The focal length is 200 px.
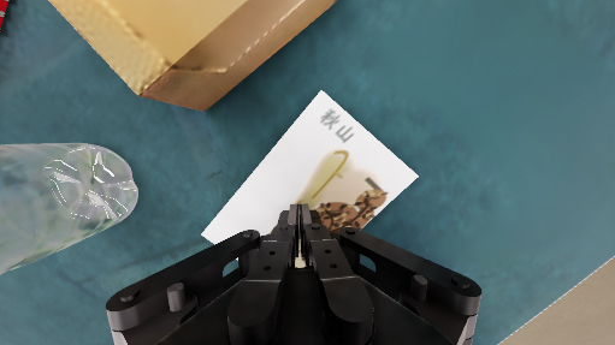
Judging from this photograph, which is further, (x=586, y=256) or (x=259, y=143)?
(x=586, y=256)

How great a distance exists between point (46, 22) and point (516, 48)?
31.4 centimetres

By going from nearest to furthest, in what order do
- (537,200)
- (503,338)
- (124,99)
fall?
(124,99), (537,200), (503,338)

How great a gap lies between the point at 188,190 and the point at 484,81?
23.3 cm

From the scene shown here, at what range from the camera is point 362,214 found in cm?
15.6

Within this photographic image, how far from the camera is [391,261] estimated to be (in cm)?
8.4

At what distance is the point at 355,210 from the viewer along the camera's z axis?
0.156 m

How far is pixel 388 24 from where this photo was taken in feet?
0.450

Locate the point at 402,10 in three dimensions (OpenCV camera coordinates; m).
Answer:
(0.064, -0.109, 0.136)

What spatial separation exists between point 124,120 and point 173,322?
0.462 ft

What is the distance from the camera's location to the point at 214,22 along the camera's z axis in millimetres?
81

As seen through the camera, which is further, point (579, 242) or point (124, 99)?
point (579, 242)

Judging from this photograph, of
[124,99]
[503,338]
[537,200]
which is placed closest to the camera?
[124,99]

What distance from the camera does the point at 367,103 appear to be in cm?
14.7

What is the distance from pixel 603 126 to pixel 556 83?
5.7 centimetres

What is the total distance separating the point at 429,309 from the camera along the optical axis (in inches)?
2.75

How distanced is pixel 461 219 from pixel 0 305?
38.1 centimetres

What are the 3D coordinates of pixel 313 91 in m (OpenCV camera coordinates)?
(0.004, -0.057, 0.143)

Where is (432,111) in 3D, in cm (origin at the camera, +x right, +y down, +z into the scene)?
(9.3, -4.6, 15.0)

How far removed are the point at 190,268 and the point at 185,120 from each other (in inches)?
4.15

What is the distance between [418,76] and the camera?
14.5 cm

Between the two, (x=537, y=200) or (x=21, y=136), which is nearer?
(x=21, y=136)

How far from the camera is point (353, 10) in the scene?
13.4 cm
